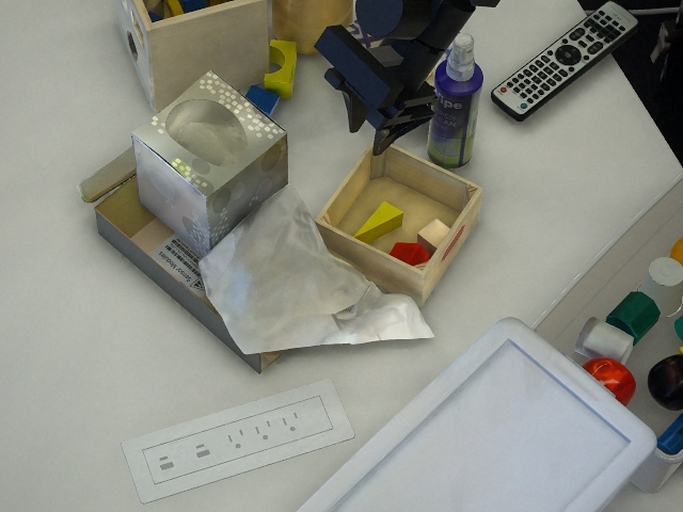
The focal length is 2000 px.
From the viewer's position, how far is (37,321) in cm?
207.6

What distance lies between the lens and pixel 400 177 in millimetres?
2172

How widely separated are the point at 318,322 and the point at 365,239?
0.143 m

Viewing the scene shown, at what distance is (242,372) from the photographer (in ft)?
6.718

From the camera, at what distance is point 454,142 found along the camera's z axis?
2.155 m

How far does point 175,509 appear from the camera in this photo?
195.9cm

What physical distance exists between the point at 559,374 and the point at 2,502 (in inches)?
22.00

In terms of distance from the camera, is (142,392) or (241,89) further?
(241,89)

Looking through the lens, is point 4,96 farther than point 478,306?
Yes

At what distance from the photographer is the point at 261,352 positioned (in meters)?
2.010

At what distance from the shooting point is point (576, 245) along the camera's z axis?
214.5 centimetres

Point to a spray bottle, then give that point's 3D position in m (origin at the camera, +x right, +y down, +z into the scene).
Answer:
(461, 123), at (0.128, -0.142, 2.128)

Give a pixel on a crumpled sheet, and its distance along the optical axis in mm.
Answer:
(258,280), 2036 mm

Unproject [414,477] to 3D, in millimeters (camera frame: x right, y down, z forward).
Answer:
(69, 209, 1879)

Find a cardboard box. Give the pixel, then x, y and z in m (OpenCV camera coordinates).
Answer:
(143, 235), at (-0.206, -0.022, 2.080)

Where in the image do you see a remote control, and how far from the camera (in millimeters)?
(582, 38), 2281 millimeters

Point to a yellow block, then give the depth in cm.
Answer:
[374,228], 211.7 cm

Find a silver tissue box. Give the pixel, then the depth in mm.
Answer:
(218, 171), 1967 mm

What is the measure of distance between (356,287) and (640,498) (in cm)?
35.8

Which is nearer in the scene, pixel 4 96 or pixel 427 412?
pixel 427 412

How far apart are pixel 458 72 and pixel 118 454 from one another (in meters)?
0.526

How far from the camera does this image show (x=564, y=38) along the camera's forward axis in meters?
2.278

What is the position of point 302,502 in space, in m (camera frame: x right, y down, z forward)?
(-0.038, 0.243, 1.966)
